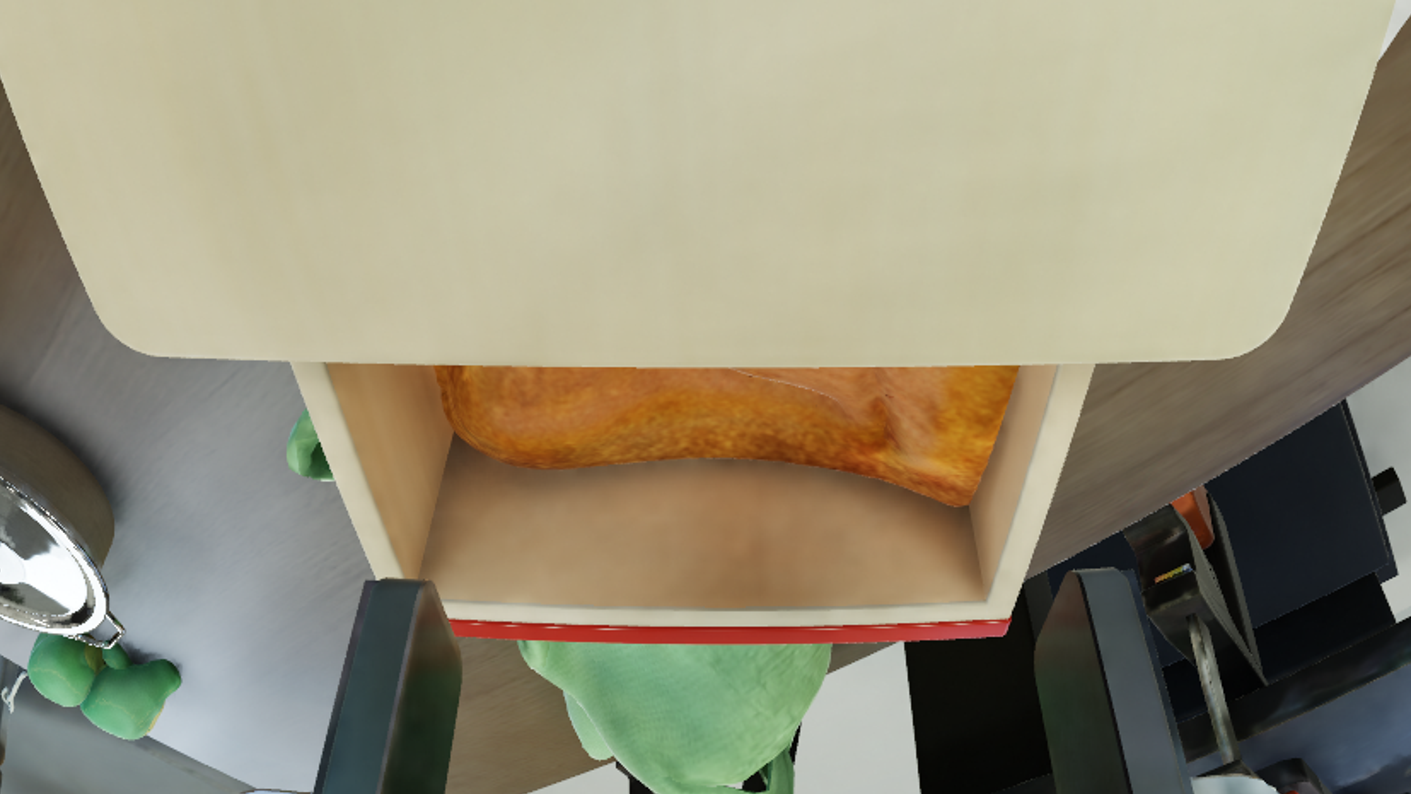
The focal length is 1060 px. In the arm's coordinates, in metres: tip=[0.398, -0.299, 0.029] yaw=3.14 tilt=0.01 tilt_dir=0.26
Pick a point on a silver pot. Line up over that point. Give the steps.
Silver pot: at (14, 451)
Going straight down, the gripper lands at: (747, 303)
Gap right in the picture ≈ -0.230 m
Gap up in the picture ≈ -0.113 m
Picture right, in the arm's axes = (cos(yaw), sin(yaw)) = (cos(3.14), sin(3.14)) = (-1.000, 0.002)
Picture up, in the arm's axes = (-sin(yaw), cos(yaw)) = (-0.002, -1.000)
Move = gap right × picture right + gap up × picture up = -0.230 × (-1.000, 0.002) + (-0.113) × (-0.002, -1.000) = (0.230, 0.113) m
New position = tip + move = (0.398, -0.299) + (0.230, 0.113) = (0.628, -0.186) m
Length of the move = √(0.230² + 0.113²) = 0.256 m
Lined up already (within 0.02 m)? 0.256 ≥ 0.02, so no
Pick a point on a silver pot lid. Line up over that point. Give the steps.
Silver pot lid: at (52, 595)
Going straight down, the gripper lands at: (747, 303)
Gap right in the picture ≈ -0.239 m
Gap up in the picture ≈ -0.173 m
Picture right, in the arm's axes = (cos(yaw), sin(yaw)) = (cos(3.14), sin(3.14)) = (-1.000, 0.002)
Picture up, in the arm's axes = (-sin(yaw), cos(yaw)) = (-0.002, -1.000)
Move = gap right × picture right + gap up × picture up = -0.239 × (-1.000, 0.002) + (-0.173) × (-0.002, -1.000) = (0.239, 0.173) m
New position = tip + move = (0.398, -0.299) + (0.239, 0.173) = (0.637, -0.126) m
Length of the move = √(0.239² + 0.173²) = 0.295 m
Lined up already (within 0.02 m)? 0.295 ≥ 0.02, so no
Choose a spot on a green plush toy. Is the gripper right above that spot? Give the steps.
Green plush toy: at (130, 707)
Going straight down, the gripper lands at: (747, 303)
Gap right in the picture ≈ -0.255 m
Gap up in the picture ≈ -0.269 m
Picture right, in the arm's axes = (cos(yaw), sin(yaw)) = (cos(3.14), sin(3.14)) = (-1.000, 0.002)
Picture up, in the arm's axes = (-sin(yaw), cos(yaw)) = (-0.002, -1.000)
Move = gap right × picture right + gap up × picture up = -0.255 × (-1.000, 0.002) + (-0.269) × (-0.002, -1.000) = (0.256, 0.268) m
New position = tip + move = (0.398, -0.299) + (0.256, 0.268) = (0.654, -0.031) m
Length of the move = √(0.256² + 0.268²) = 0.371 m
Lined up (within 0.02 m)? 0.371 ≥ 0.02, so no
